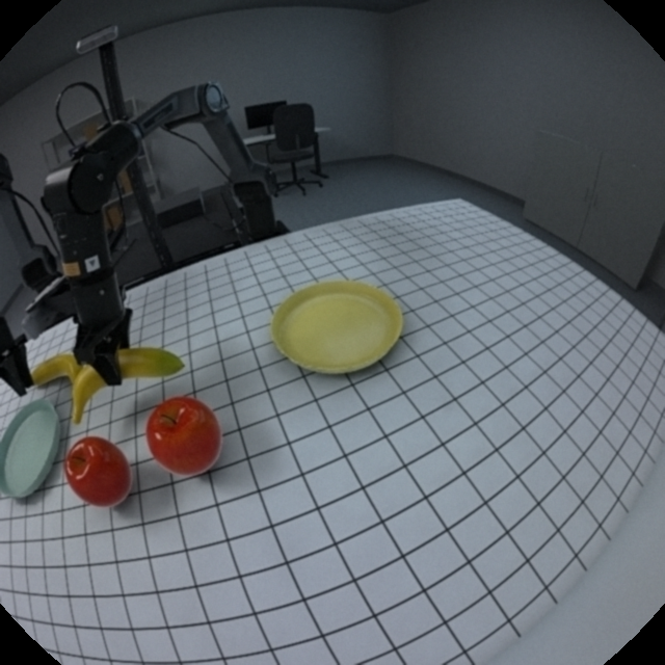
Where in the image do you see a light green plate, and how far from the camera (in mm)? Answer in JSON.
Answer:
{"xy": [31, 424], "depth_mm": 306}

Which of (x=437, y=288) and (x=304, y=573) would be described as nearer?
(x=304, y=573)

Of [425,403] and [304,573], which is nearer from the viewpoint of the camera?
[304,573]

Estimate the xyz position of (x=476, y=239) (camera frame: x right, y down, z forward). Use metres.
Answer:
(0.335, -0.217, 0.610)

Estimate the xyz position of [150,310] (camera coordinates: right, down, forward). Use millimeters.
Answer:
(-361, -44, 507)

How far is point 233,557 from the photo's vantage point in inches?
8.31

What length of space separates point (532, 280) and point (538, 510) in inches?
17.21

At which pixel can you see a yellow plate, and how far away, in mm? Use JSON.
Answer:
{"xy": [316, 341], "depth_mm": 405}

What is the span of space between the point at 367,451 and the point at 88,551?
0.358 metres

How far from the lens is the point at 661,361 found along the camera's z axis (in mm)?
298

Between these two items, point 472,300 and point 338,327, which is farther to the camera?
point 472,300

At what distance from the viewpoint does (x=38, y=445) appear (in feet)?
0.918

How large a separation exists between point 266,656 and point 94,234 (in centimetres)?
42.0

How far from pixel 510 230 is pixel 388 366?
58.1cm

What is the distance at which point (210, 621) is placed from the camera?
0.159 metres

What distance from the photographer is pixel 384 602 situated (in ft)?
0.577

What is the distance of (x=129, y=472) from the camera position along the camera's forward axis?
0.809 ft

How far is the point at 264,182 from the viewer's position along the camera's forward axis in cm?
57.0

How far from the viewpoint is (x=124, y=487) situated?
229 mm
